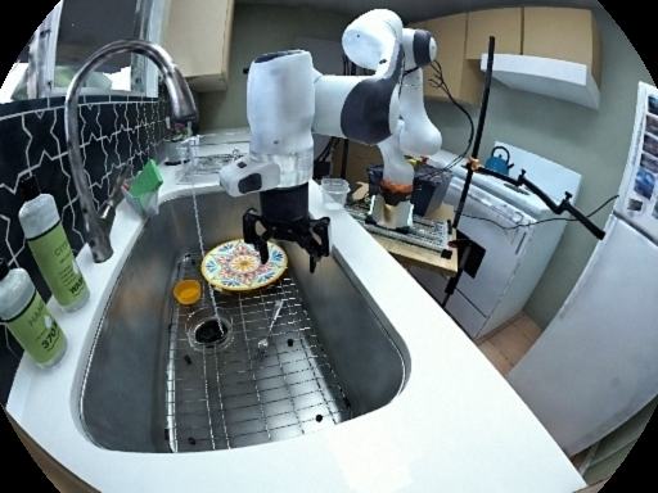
What depth does the camera see the green sponge seen at (145, 181) at in cm? Answer in a sentence.
=> From where the picture was taken, the green sponge seen at (145, 181) is about 48.1 centimetres away.
Give me the depth of the clear plastic container seen at (330, 191). Measure in cm. Answer in a sentence.
=> In camera coordinates, the clear plastic container seen at (330, 191) has a depth of 56.2 centimetres.
How far is the steel fork seen at (275, 313) from me, looking through this camera in cm? Answer in a sentence.
=> The photo places the steel fork seen at (275, 313) at a depth of 57.9 centimetres.
Order the tall soap bottle seen at (61, 268) and the short soap bottle seen at (62, 338) by distance to the camera: which is closest? Answer in a sentence.
=> In the comparison between the tall soap bottle seen at (61, 268) and the short soap bottle seen at (62, 338), the closer to the camera is the short soap bottle.
